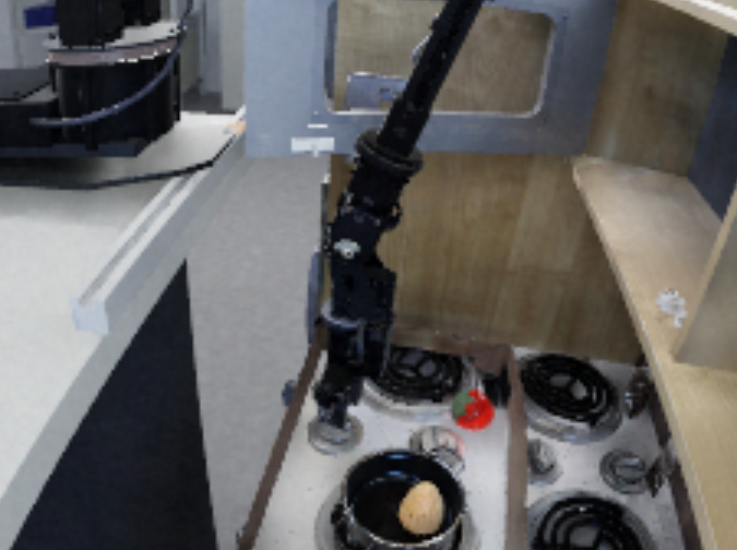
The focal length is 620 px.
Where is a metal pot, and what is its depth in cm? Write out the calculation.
Pixel: (378, 492)
Edge pixels: (341, 502), (465, 502)
Apparent size = 465 - 341 = 124 px
Actual size ≈ 9.9 cm
Depth = focal length × actual size / apparent size = 620 × 9.9 / 124 = 49.5 cm
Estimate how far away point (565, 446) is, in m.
0.58
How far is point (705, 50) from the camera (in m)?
0.45
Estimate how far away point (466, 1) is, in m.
0.32
